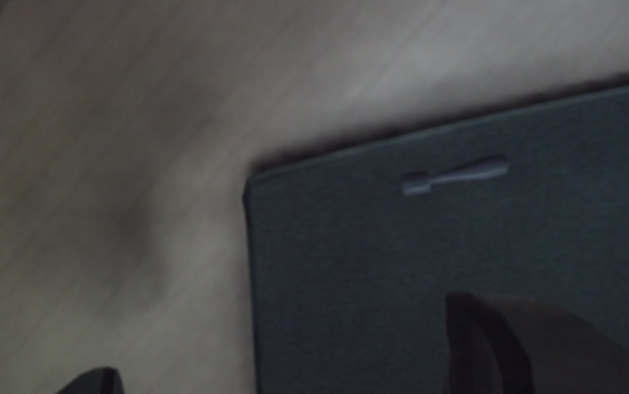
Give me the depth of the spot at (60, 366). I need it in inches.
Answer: approx. 5.1 inches
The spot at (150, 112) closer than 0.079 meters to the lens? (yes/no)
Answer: no
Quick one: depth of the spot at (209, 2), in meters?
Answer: approx. 0.102 meters
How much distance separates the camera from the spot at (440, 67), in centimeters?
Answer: approx. 10.5 centimeters
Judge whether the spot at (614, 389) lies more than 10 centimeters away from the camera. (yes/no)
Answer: no
